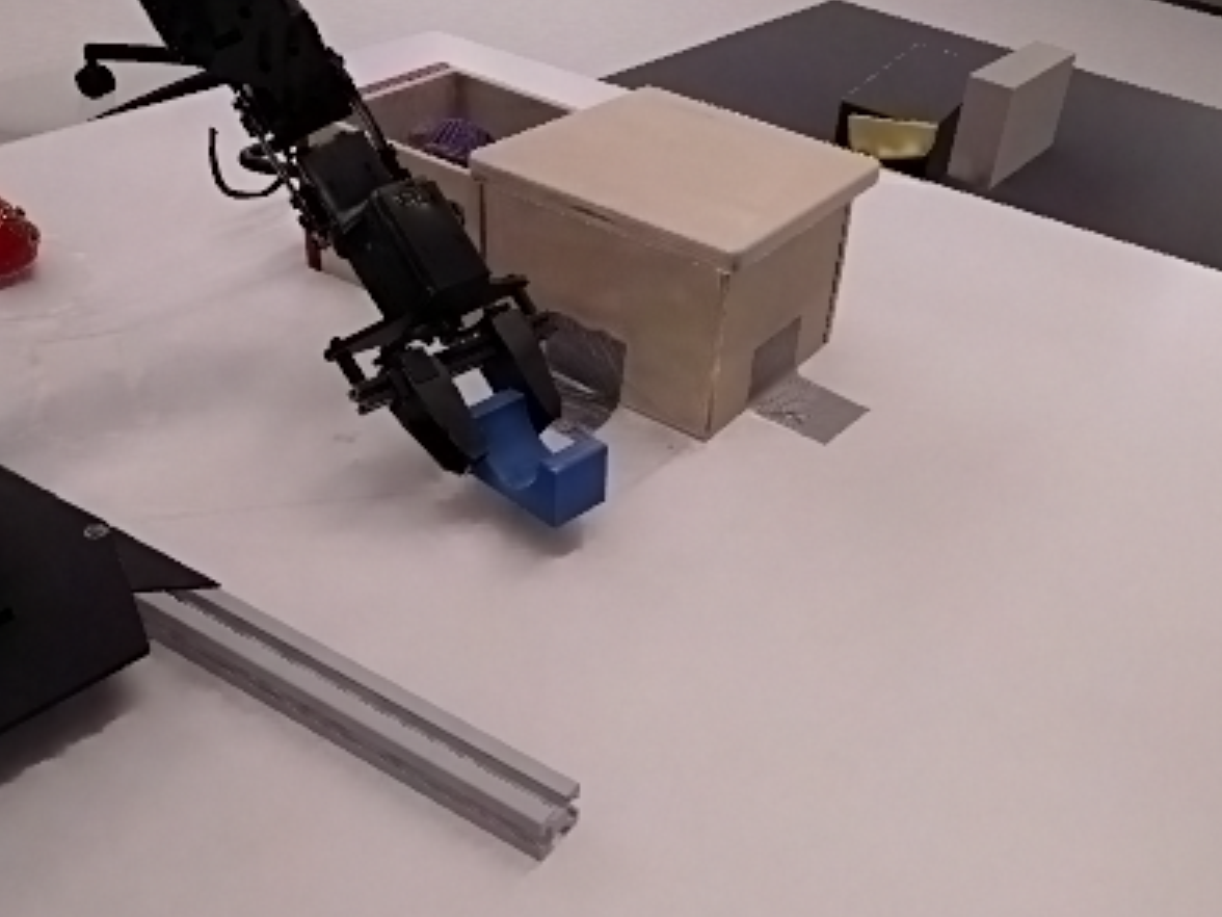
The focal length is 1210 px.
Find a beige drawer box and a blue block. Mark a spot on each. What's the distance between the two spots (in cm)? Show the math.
Beige drawer box: at (659, 244), depth ≈ 53.0 cm
Blue block: at (500, 416), depth ≈ 50.9 cm
Gap in the image plane ≈ 10.1 cm
Depth gap = 53.0 - 50.9 = 2.1 cm
Distance = √(gap in the image plane² + depth gap²) = √(10.1² + 2.1²) = 10.3 cm
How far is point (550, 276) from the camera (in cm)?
57.8
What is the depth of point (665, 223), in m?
0.529
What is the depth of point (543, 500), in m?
0.488
